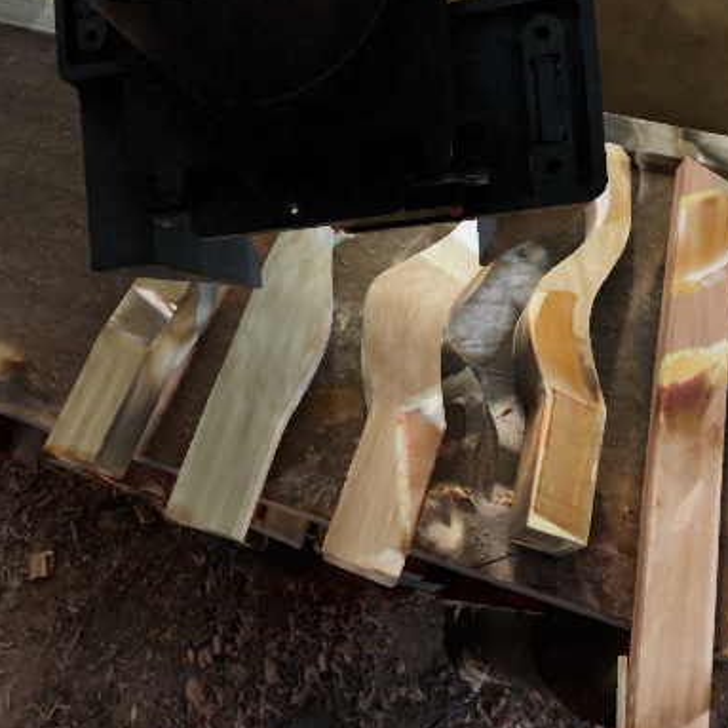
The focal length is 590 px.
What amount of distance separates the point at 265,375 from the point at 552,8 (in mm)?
355

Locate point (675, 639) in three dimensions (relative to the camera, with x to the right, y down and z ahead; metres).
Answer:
(0.215, 0.191, 0.426)

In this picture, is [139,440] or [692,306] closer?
[139,440]

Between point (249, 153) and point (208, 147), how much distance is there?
0.033 feet

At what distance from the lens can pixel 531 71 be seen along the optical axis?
13.4 cm

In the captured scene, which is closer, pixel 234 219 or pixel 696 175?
pixel 234 219

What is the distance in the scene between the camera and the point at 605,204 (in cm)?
57.1

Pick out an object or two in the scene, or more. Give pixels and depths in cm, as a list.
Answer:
- curved wooden furniture leg (552,487): 42.9 cm
- large leg blank (286,320): 46.6 cm
- reddish wooden plank (671,660): 42.1 cm

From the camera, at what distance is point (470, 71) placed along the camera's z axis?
13.8 centimetres

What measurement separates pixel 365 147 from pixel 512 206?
1.40 inches

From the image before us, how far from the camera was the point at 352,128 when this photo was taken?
0.124 m

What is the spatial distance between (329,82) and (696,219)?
55.6 cm

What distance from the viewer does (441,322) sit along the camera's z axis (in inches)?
17.63

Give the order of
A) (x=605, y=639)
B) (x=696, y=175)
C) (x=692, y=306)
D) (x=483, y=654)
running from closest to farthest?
(x=692, y=306) < (x=696, y=175) < (x=605, y=639) < (x=483, y=654)

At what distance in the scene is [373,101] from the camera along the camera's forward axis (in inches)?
4.85

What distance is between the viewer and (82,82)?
0.513ft

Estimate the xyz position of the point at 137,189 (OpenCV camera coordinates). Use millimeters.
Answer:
(-62, -48, 158)

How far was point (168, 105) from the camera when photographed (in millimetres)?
131
